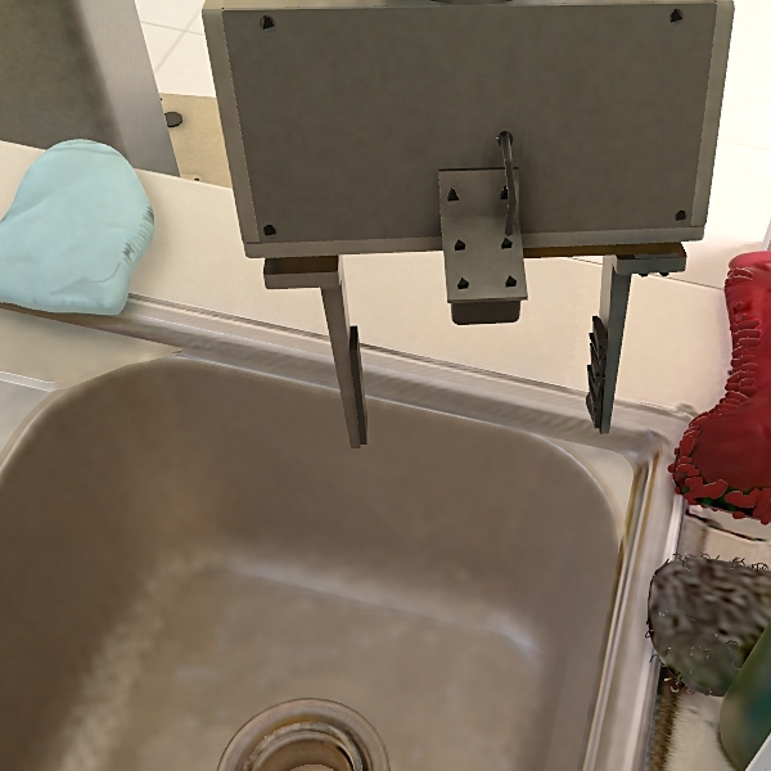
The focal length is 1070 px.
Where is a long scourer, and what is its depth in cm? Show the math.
Position in the image: (707, 645)
Endpoints: (705, 695), (728, 561)
Size in pixels = √((728 − 705)² + (695 − 561)²) = 136 px
Actual size ≈ 7.1 cm
Distance from the camera = focal length × actual size / size in pixels = 1070 × 7.1 / 136 = 55.9 cm
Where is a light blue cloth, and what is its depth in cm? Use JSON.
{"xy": [81, 226], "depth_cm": 64.3}
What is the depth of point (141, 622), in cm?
72.6
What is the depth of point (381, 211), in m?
0.37
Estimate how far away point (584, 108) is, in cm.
35.2
